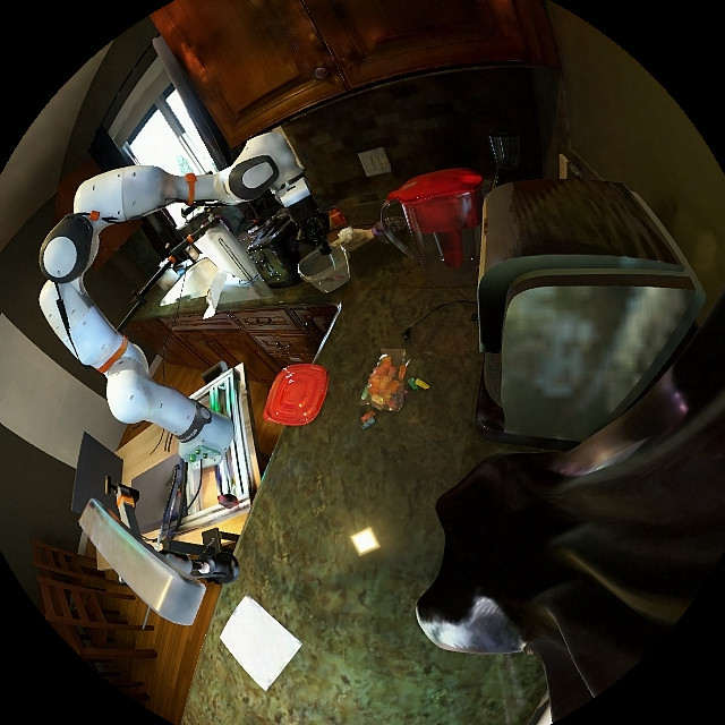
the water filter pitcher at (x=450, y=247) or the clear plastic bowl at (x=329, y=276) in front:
The water filter pitcher.
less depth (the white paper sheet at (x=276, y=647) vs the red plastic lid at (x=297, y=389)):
The white paper sheet.
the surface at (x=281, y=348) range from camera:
121.2 cm.
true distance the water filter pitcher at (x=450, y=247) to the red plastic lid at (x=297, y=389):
46.9 cm.
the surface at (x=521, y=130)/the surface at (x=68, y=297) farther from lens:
The surface at (x=521, y=130).
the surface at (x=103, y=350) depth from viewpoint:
40.3 cm.
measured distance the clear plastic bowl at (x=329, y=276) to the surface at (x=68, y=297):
65.7 cm.
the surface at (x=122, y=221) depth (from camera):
34.9 cm.
